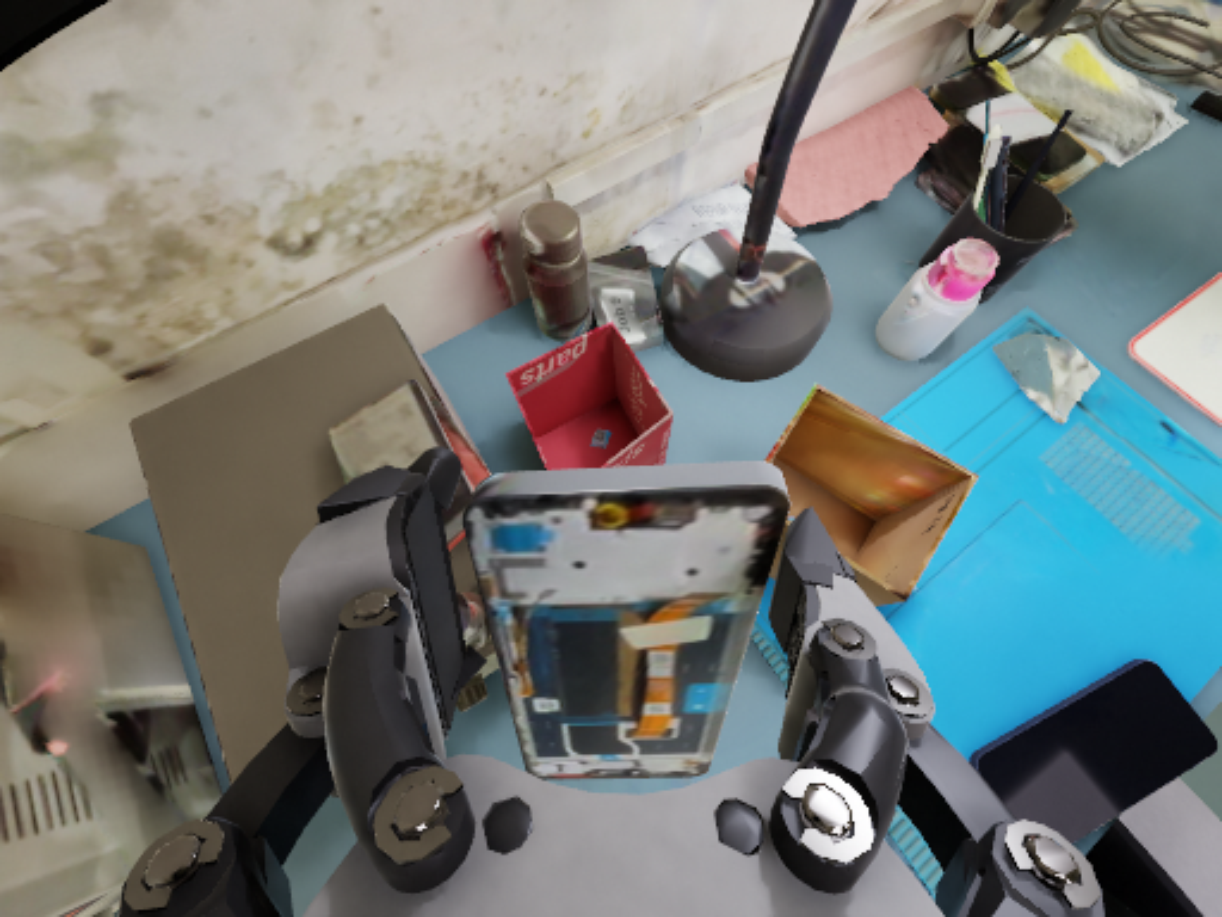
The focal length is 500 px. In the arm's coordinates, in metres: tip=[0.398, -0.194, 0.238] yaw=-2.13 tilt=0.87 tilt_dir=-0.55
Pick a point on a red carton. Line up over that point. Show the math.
Red carton: pixel (566, 409)
Where the gripper would land: (618, 612)
Error right in the image ~ -0.047 m
Error up in the image ~ 0.175 m
Image right, in the arm's axes = (cos(yaw), sin(yaw)) = (cos(-2.13), sin(-2.13)) = (-0.531, -0.848)
Image up, in the arm's axes = (-sin(yaw), cos(yaw)) = (0.848, -0.531)
Move = error right * image right + error up * image up = -0.047 * (-0.531, -0.848) + 0.175 * (0.848, -0.531) = (0.173, -0.053) m
New position = tip + move = (0.398, -0.194) + (0.173, -0.053) = (0.571, -0.247) m
Length of the move = sqrt(0.173**2 + (-0.053)**2) = 0.181 m
Lined up to begin with (within 0.02 m)? 0.181 >= 0.02, so no
